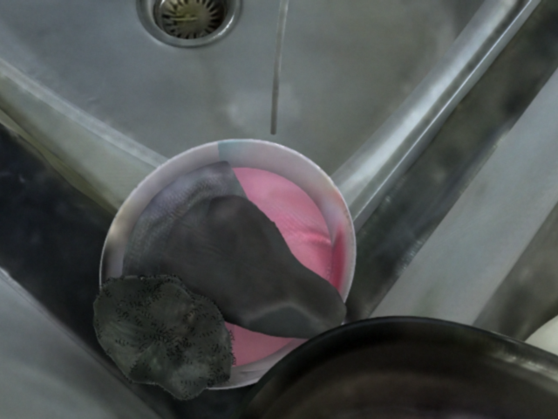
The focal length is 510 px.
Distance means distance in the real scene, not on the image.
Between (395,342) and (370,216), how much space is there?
0.224 m

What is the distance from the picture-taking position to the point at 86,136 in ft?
1.084

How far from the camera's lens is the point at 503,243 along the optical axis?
177mm

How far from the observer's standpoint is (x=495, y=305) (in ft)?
0.489

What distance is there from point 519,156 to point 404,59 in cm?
31.8

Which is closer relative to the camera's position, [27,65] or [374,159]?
[374,159]

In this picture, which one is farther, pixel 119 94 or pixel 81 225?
pixel 119 94

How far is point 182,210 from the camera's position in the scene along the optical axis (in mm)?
250

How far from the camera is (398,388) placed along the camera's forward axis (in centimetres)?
12.9

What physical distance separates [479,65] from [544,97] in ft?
0.181

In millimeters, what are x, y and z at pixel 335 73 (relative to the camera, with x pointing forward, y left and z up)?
(549, -61, 146)

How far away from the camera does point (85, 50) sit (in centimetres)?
54.6

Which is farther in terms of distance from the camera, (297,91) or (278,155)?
(297,91)

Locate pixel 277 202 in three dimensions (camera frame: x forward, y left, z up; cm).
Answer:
(27.1, 0.1, 0.4)

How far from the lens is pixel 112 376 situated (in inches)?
11.49

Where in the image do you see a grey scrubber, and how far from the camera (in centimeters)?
(136,308), 21.6 centimeters

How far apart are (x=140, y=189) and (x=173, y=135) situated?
28.7 cm

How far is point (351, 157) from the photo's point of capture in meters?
0.340
